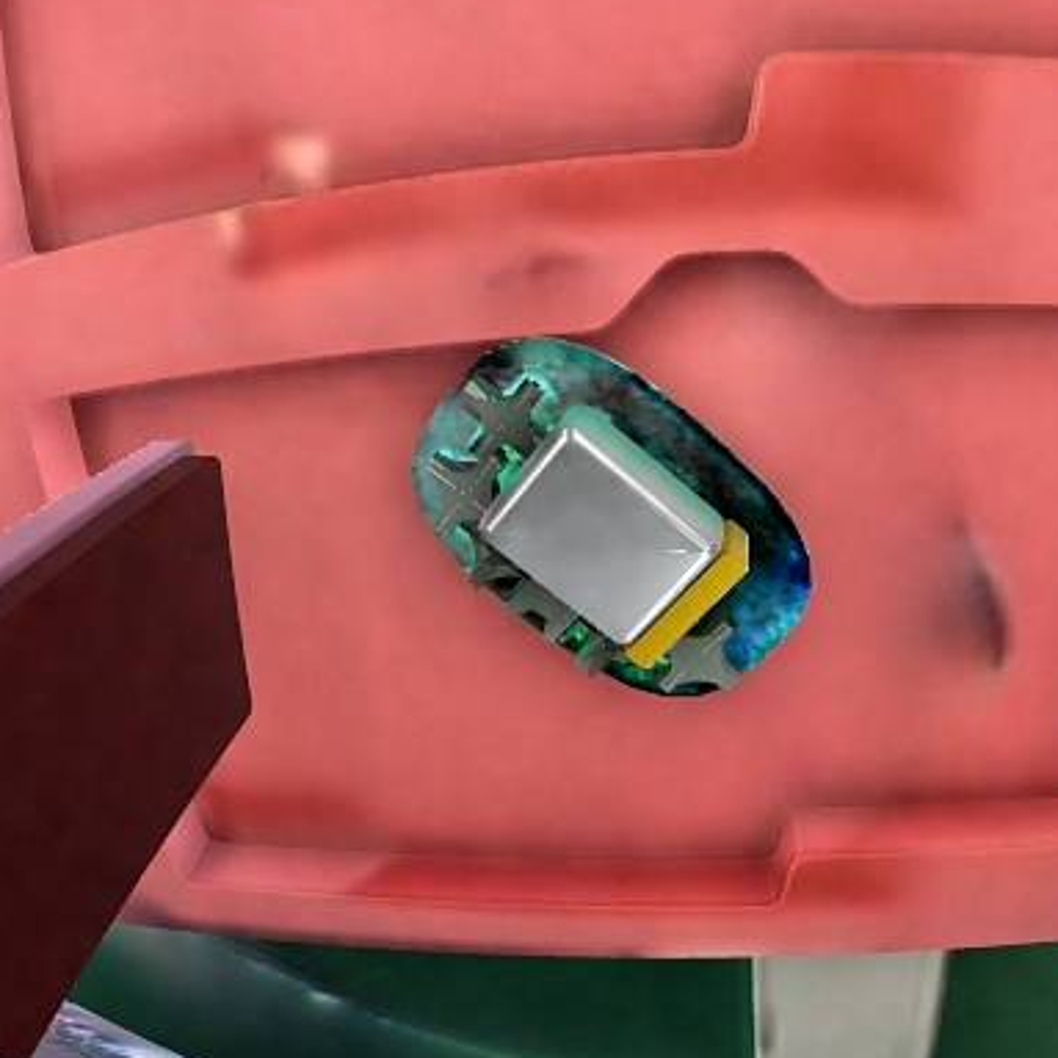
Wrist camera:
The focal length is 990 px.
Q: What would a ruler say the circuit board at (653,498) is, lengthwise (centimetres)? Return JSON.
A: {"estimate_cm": 5.3}
